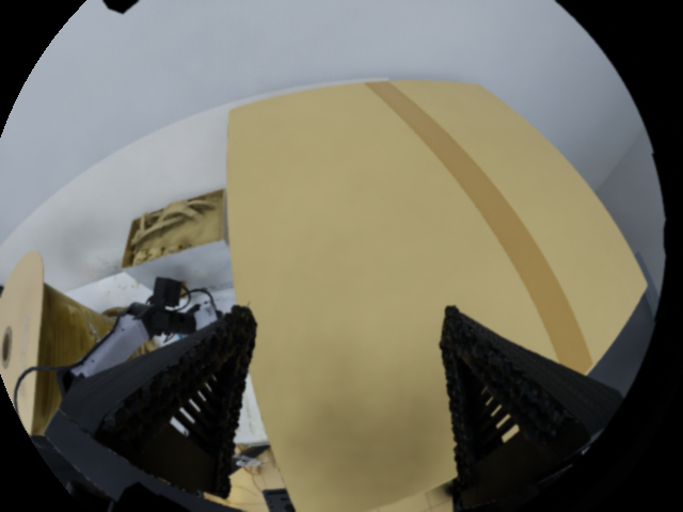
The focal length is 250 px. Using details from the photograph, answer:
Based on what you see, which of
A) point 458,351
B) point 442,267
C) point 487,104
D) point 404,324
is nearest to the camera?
point 458,351

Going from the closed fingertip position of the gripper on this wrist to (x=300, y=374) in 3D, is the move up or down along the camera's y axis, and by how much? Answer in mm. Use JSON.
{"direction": "down", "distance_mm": 55}

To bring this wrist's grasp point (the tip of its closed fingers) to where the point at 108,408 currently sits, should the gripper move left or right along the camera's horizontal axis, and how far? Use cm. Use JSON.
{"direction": "left", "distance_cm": 4.8}

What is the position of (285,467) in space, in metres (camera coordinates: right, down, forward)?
(-0.038, 0.143, 0.122)

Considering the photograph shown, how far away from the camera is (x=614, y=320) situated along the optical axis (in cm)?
15.3

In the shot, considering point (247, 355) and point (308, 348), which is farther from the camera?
point (308, 348)

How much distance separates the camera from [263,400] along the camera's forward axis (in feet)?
0.479

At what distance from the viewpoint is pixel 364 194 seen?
0.761 ft

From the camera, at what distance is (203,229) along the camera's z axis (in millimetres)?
533

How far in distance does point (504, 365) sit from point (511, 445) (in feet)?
0.076

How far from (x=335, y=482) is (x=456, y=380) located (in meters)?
0.120

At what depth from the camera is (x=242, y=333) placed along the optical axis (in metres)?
0.090

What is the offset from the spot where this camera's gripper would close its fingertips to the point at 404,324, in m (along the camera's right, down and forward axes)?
(0.044, 0.023, 0.072)

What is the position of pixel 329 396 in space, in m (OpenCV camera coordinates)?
(-0.008, 0.094, 0.148)

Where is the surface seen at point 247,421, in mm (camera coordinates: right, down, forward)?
(-204, 358, 427)

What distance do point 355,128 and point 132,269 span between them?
1.997 feet

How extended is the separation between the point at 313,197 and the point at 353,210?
4.1cm

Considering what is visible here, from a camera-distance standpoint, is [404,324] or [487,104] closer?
[404,324]

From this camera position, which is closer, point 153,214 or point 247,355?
point 247,355

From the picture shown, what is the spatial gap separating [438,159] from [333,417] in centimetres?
27.6

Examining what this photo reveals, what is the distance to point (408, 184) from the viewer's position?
9.41 inches

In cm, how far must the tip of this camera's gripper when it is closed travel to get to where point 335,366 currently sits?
7.6

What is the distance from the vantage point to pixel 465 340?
74mm

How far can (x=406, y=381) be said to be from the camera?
0.152 meters

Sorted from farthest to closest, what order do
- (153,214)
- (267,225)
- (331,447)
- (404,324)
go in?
(153,214), (267,225), (404,324), (331,447)

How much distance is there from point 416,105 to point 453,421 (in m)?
0.399

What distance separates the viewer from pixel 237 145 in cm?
28.2
